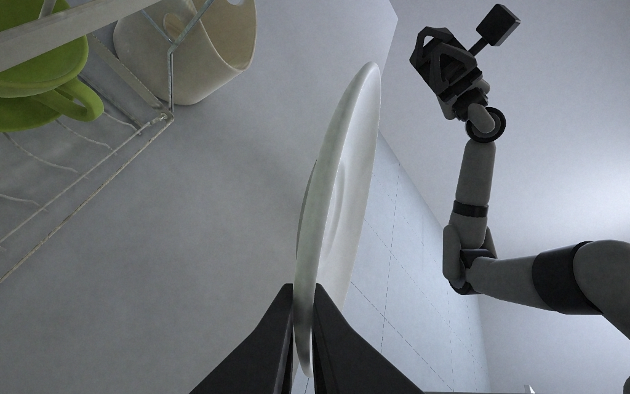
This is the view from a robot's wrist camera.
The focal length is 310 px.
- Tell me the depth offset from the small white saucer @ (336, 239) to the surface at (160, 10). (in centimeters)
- 12.7 cm
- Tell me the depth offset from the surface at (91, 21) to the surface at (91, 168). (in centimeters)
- 17.5 cm
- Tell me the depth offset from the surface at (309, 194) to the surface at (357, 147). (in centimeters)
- 8.3 cm
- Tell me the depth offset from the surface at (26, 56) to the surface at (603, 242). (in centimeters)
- 28.9 cm
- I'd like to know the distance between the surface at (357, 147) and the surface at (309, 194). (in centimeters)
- 9.1 cm
